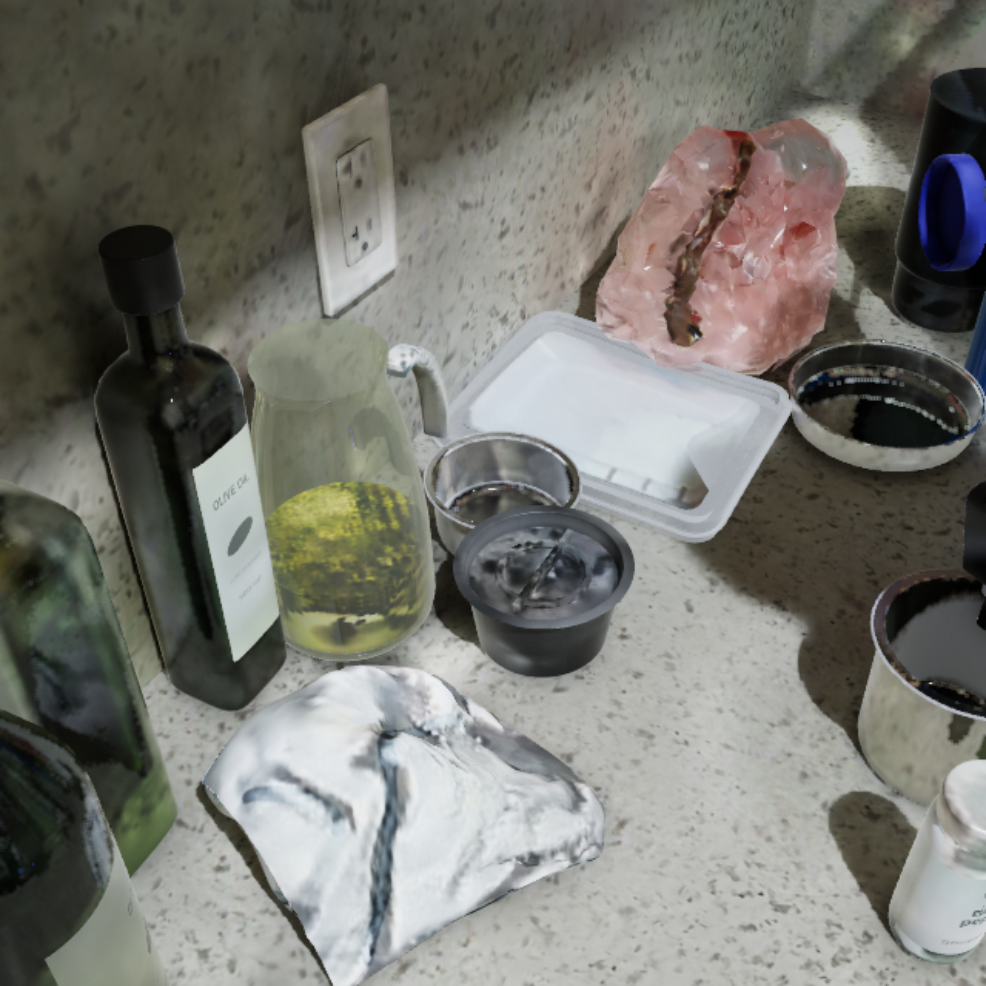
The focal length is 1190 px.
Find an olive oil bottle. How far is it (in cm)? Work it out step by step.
Position in the image: (181, 541)
Edge pixels: (125, 521), (260, 498)
Apparent size = √((260 − 125)² + (521 − 498)²) = 137 px
Real size ≈ 6.6 cm
Depth = focal length × real size ÷ apparent size = 1190 × 6.6 ÷ 137 = 57.3 cm
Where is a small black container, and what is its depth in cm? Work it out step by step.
Position in the image: (515, 586)
Edge pixels: (519, 506), (584, 665)
Apparent size = √((584 − 519)² + (665 − 506)²) = 172 px
Real size ≈ 9.9 cm
Depth = focal length × real size ÷ apparent size = 1190 × 9.9 ÷ 172 = 68.5 cm
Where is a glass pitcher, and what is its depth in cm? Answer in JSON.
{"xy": [347, 422], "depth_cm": 59.2}
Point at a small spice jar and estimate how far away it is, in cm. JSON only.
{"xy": [951, 928], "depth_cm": 51.9}
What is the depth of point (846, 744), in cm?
63.7
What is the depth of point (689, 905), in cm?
56.8
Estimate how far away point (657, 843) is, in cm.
59.3
